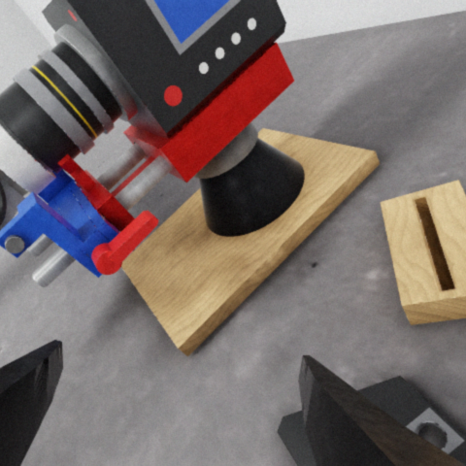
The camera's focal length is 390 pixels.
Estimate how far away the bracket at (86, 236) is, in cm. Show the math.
Actual size: about 6.3 cm
Opposite edges: (19, 203), (127, 256)
Size in pixels = sqrt((127 - 19)^2 + (256 - 203)^2) = 120 px
Depth = focal length * actual size / size in pixels = 390 * 6.3 / 120 = 20.5 cm
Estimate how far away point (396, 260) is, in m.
0.199
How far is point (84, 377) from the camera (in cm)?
30.5
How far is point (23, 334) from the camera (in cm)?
40.3
